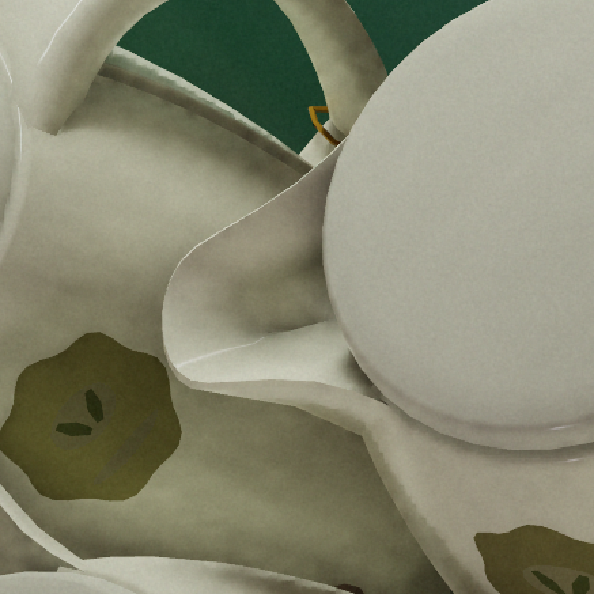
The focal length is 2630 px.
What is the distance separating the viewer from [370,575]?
1.972 feet

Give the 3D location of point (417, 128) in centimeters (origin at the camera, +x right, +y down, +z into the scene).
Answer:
(2.1, -2.9, 45.9)

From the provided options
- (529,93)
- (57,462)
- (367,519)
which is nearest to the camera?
(529,93)

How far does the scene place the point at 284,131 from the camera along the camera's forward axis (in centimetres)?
73.8

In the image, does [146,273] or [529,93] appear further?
[146,273]

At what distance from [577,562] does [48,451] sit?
119 mm

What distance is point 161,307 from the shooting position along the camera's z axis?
526 millimetres

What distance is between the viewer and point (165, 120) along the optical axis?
1.798 ft

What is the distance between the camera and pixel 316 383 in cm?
45.7

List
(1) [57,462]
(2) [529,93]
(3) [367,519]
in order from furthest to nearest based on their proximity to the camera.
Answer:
(3) [367,519] > (1) [57,462] > (2) [529,93]

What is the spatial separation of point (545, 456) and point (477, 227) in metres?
0.041

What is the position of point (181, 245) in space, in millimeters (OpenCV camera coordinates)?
(-23, -10, 532)

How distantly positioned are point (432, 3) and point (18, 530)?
0.985ft

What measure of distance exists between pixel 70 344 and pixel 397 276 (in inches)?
3.49

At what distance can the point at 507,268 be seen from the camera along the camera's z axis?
1.445 feet

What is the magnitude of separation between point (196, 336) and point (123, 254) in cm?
4.5

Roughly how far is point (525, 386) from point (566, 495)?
0.070ft

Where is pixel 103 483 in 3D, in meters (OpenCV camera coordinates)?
(-0.039, 0.038, 0.531)

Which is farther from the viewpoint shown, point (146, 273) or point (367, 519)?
point (367, 519)

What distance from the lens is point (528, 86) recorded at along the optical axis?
45.2 centimetres

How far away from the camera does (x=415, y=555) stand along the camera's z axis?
612 mm

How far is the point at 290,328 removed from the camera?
1.587ft
